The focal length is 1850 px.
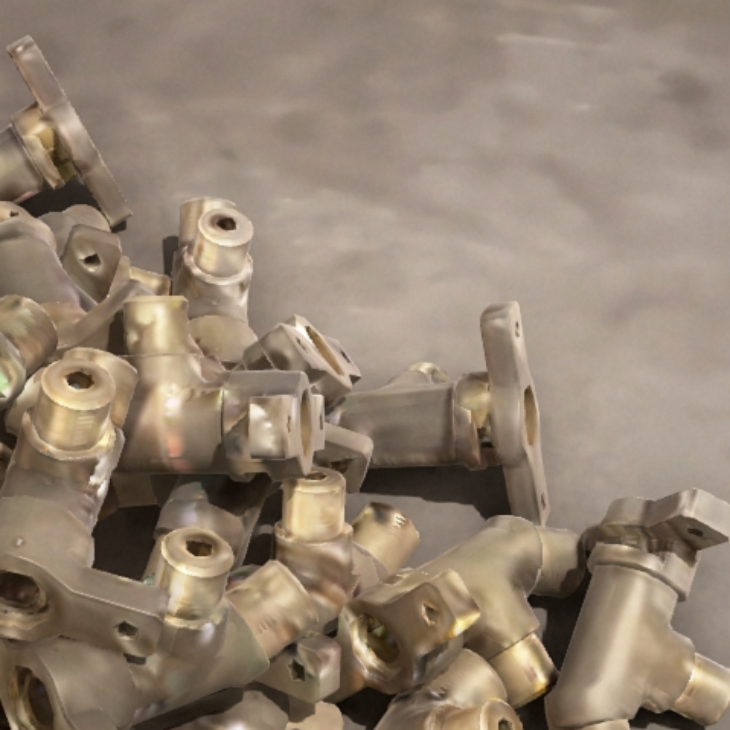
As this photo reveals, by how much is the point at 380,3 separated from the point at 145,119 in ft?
0.192

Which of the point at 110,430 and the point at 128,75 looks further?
the point at 128,75

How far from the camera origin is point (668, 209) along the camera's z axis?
1.130 ft

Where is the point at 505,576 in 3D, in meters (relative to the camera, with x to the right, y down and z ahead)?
(0.020, 0.031, 0.269)

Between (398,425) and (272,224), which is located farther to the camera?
(272,224)

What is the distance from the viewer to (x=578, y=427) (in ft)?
1.016

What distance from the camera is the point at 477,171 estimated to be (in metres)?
0.351

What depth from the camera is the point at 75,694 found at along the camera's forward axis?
0.222 metres

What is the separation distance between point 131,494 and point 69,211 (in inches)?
2.41

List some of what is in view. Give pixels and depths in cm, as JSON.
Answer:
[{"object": "valve", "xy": [483, 422], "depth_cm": 28.4}]

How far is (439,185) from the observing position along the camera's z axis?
34.8 cm

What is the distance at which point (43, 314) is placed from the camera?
255mm

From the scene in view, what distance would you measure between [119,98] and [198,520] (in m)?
0.137

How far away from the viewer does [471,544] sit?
0.272 meters

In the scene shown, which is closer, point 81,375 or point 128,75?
point 81,375

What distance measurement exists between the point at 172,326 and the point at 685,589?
0.270ft

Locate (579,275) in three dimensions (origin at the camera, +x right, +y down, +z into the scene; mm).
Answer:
(39, -16, 333)

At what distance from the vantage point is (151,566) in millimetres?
251
